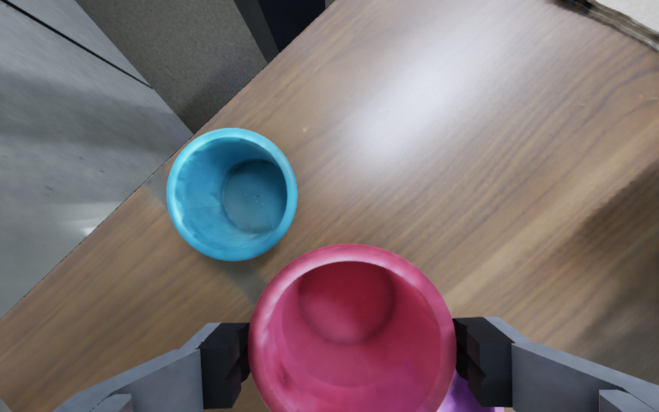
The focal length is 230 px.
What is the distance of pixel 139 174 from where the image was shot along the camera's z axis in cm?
54.1

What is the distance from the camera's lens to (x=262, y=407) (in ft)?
0.595

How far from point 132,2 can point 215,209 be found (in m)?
1.518

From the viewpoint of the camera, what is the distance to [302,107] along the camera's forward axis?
17.3 centimetres

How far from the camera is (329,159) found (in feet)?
0.568

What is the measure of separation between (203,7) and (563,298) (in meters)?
1.485

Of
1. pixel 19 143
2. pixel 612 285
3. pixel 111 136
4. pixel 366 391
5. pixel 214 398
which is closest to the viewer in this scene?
pixel 214 398

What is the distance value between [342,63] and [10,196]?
447 millimetres

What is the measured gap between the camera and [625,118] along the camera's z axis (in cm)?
16.3

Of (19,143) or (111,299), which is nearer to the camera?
(111,299)

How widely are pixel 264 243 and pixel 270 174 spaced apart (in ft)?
0.205

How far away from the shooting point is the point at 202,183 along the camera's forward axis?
153 mm

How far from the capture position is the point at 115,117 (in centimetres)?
63.4

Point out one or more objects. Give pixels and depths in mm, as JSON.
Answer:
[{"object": "pink stacking cup", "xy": [301, 346], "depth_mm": 107}]

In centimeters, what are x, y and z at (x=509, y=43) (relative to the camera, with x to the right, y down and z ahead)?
(12.7, -11.5, 16.5)

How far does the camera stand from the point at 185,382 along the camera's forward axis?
6.3 centimetres

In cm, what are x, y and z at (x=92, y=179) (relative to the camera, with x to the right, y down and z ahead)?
(-42.8, -4.7, 42.2)

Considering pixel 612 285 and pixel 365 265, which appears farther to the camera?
pixel 612 285
